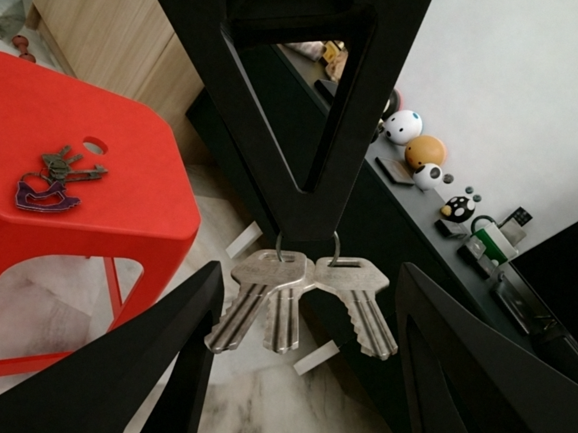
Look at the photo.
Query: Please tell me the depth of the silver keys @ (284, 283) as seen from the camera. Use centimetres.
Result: It's 10.6 cm away.
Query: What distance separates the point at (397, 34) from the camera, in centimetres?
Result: It's 8.9 cm away.
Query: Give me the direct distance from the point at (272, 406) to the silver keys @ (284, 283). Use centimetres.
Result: Looks like 102.3 cm.
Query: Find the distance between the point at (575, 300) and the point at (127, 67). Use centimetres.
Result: My estimate is 126.5 cm.
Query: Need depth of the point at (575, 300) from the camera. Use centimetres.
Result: About 90.7 cm from the camera.
